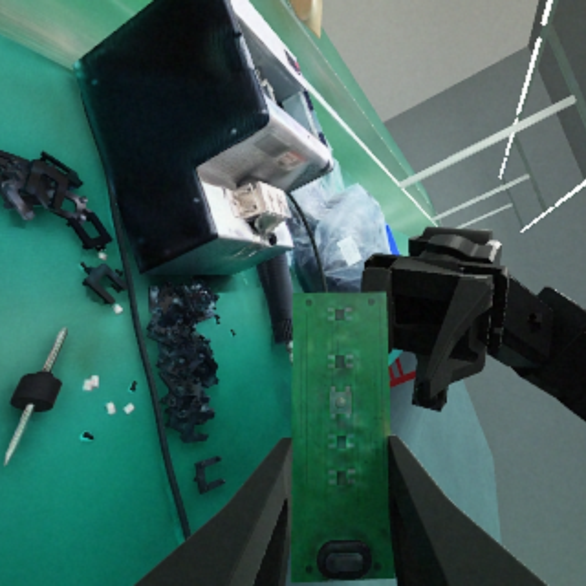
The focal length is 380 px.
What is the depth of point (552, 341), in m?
0.44
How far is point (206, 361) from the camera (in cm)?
31.0
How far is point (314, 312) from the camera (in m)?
0.11
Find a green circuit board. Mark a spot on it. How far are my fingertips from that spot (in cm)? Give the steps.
Where the fingertips would meet: at (340, 453), depth ≈ 10.7 cm
Green circuit board: at (358, 423), depth ≈ 10.4 cm
Ahead = object depth − fingertip depth = 10.4 − 10.7 = -0.3 cm
Right of the fingertips ≈ 0.5 cm
Down from the fingertips ≈ -0.9 cm
Total distance = √(ahead² + right² + down²) = √((-0.3)² + 0.5² + (-0.9)²) = 1.1 cm
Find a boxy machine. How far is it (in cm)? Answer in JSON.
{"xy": [169, 77], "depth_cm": 28.0}
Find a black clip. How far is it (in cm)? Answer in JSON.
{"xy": [57, 200], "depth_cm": 24.0}
